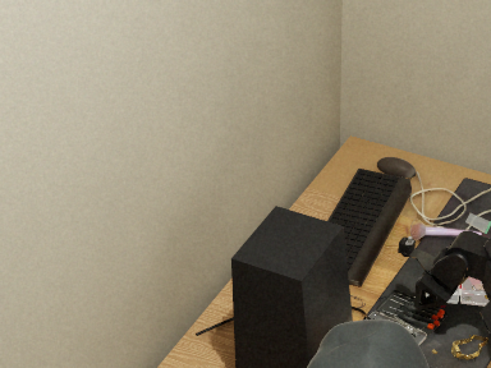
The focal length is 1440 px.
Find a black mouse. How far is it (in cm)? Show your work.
Location: (385, 164)
Endpoints: (377, 162), (416, 171)
Apparent size = √((416 - 377)² + (171 - 162)²) = 40 px
Actual size ≈ 9.2 cm
Distance = focal length × actual size / apparent size = 1440 × 9.2 / 40 = 331.2 cm
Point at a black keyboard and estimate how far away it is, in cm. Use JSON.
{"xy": [366, 237], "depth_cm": 303.6}
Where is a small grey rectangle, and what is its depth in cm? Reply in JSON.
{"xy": [472, 221], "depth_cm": 309.4}
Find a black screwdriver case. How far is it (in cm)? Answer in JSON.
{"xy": [395, 304], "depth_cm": 288.1}
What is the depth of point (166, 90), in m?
2.533
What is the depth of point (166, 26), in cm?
247.1
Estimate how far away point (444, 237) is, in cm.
306.1
